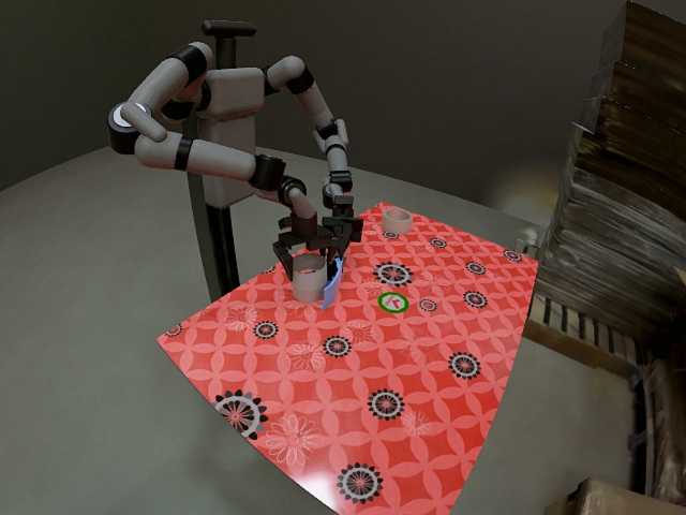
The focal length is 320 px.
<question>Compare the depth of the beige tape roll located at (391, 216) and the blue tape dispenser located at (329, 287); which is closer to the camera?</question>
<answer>The blue tape dispenser.</answer>
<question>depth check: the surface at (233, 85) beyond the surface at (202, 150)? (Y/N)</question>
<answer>Y.</answer>
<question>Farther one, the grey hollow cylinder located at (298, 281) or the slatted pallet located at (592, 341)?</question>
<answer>The slatted pallet.</answer>
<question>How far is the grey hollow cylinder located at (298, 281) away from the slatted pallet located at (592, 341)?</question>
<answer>1.777 m.</answer>
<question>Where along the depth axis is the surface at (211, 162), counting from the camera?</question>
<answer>0.504 m.</answer>
